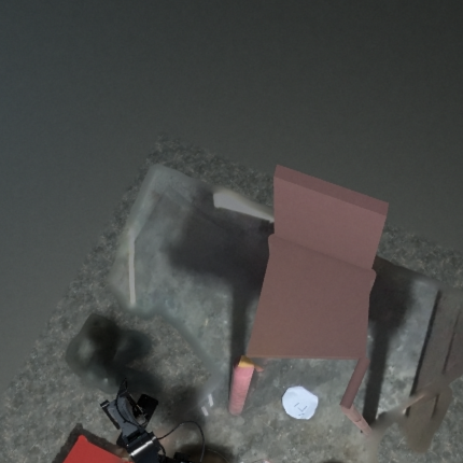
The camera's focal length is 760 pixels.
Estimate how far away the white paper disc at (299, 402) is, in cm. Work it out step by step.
Physical span: about 12.3 cm
Edge pixels: (284, 395), (315, 410)
Span in pixels = sqrt((315 - 284)^2 + (410 - 395)^2) = 34 px
Distance from the camera = focal length * physical span / span in pixels = 760 * 12.3 / 34 = 274.9 cm
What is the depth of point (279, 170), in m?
2.134
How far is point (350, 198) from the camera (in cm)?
209.3
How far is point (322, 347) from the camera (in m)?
2.315
